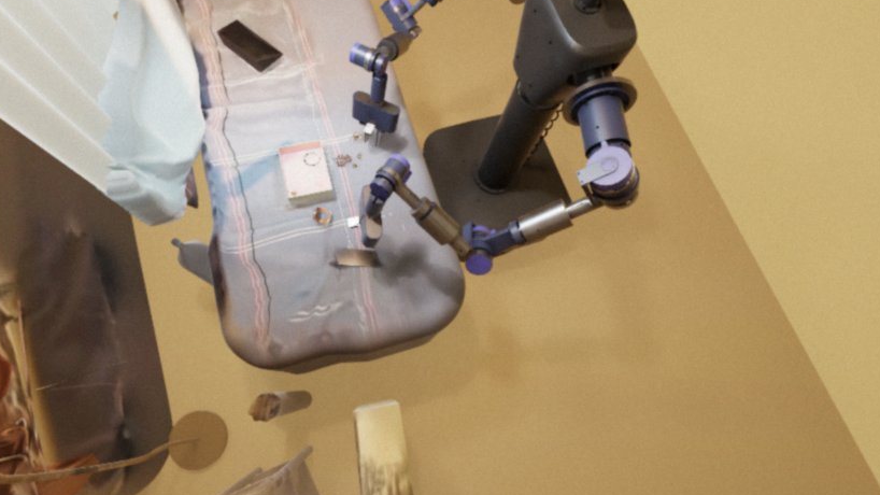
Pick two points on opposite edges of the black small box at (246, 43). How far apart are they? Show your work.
Real size ≈ 23.0 cm
Edge pixels: (224, 27), (272, 63)
Apparent size = √((272 − 224)² + (63 − 27)²) = 60 px
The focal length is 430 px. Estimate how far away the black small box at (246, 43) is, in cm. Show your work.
Depth = focal length × real size ÷ apparent size = 430 × 23.0 ÷ 60 = 164.8 cm
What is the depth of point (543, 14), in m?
1.087
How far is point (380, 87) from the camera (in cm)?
132.4
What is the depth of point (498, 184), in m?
1.848
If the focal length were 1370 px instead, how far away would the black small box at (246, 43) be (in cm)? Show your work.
Depth = focal length × real size ÷ apparent size = 1370 × 23.0 ÷ 60 = 525.2 cm
